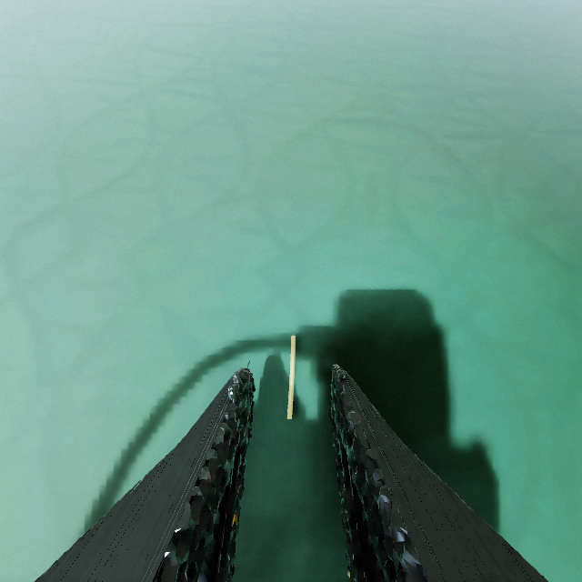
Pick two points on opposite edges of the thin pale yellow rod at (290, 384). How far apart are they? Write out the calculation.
Physical size ≈ 3.4 cm
Edges: (289, 419), (293, 335)
Size in the image = sqrt((293 - 289)^2 + (419 - 335)^2) = 84 px
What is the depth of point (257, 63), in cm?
20.1
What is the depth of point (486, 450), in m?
0.106
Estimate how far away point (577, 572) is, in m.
0.092
